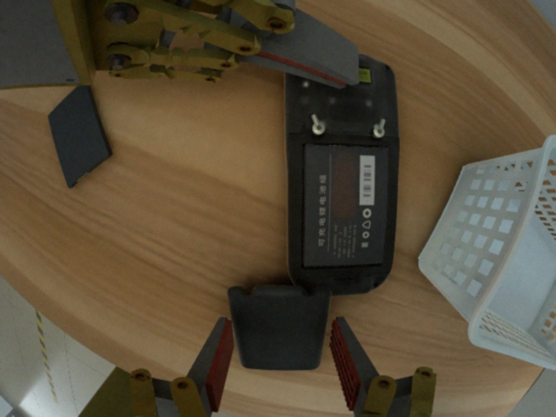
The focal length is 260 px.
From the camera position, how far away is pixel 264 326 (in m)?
0.155

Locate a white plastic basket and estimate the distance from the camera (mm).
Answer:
(486, 251), 105 mm

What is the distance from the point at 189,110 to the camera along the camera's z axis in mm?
158

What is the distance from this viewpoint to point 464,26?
146 mm

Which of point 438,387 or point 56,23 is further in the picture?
point 438,387

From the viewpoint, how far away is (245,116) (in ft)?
0.521

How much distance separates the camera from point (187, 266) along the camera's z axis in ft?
0.565

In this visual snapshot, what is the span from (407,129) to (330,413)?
0.268 meters

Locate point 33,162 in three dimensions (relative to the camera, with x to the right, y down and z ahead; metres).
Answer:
(-0.232, -0.043, 0.160)

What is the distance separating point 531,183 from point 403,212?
9.4cm

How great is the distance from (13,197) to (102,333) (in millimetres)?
171

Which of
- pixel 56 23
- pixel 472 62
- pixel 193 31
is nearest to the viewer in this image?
pixel 56 23

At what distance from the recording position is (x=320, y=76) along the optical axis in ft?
0.367

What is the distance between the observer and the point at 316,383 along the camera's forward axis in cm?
18.8

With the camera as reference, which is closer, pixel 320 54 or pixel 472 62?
pixel 320 54

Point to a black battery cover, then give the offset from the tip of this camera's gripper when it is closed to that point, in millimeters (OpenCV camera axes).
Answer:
[273,327], offset (-5, 1, 8)

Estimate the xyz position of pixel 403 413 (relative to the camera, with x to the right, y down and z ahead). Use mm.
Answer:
(54, 89, 75)

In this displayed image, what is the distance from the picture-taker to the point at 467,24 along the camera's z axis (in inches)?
5.72

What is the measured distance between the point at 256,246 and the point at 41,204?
0.683 feet
